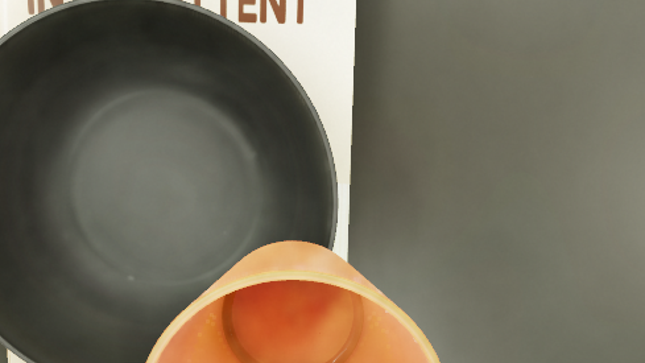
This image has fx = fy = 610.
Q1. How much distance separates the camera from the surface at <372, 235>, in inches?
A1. The camera is 14.5 inches from the surface at <372, 235>.

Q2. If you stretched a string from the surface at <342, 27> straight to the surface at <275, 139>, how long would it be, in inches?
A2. Approximately 2.7 inches.

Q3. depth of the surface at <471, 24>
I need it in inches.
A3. It's 14.0 inches away.

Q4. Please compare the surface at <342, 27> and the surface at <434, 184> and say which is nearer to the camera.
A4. That's the surface at <342, 27>.

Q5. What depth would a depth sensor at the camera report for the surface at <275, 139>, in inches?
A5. Roughly 11.8 inches.

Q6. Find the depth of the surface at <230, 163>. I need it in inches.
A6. It's roughly 12.3 inches from the lens.

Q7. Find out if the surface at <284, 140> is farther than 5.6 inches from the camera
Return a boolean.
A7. True

